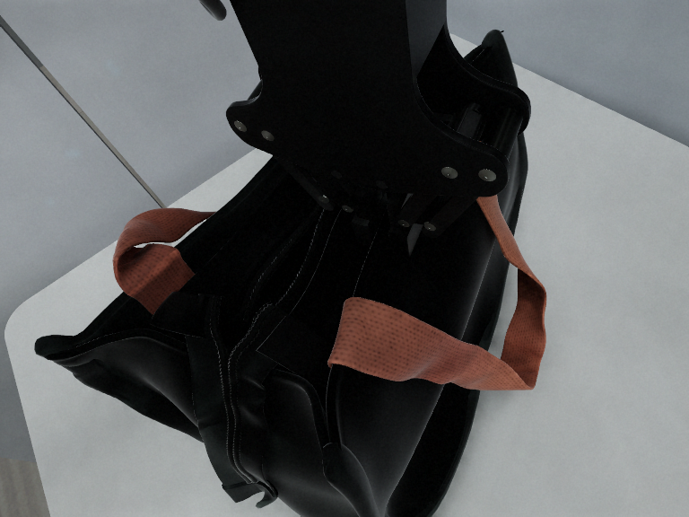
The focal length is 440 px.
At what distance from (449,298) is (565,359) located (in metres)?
0.156

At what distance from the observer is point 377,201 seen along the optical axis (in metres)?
0.174

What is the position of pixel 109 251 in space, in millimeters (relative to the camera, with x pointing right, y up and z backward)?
(-244, 7, -452)

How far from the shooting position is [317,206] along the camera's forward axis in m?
0.204

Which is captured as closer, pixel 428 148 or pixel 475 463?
pixel 428 148

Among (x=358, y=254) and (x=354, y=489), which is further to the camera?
(x=358, y=254)

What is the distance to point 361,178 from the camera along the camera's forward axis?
0.139m

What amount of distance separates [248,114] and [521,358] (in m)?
0.225

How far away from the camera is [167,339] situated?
171mm

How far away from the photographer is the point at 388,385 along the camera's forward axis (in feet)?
0.560

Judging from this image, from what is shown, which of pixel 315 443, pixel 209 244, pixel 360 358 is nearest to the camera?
pixel 360 358

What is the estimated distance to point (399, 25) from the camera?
87mm

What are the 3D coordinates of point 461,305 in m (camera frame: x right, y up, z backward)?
(0.059, -0.024, -0.218)

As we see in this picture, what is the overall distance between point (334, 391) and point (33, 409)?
0.360 m

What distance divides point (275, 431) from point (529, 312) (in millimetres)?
168

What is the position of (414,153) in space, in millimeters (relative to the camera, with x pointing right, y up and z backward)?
(19, 28, -118)

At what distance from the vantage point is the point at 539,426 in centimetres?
29.1

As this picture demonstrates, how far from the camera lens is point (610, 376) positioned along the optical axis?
0.298 metres

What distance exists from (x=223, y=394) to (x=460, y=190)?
120mm

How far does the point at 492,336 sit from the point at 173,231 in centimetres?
23.2

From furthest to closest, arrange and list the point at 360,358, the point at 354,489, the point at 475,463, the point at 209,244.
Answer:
the point at 475,463, the point at 209,244, the point at 360,358, the point at 354,489

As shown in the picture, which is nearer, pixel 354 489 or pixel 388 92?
pixel 388 92

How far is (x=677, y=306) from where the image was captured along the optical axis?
314mm
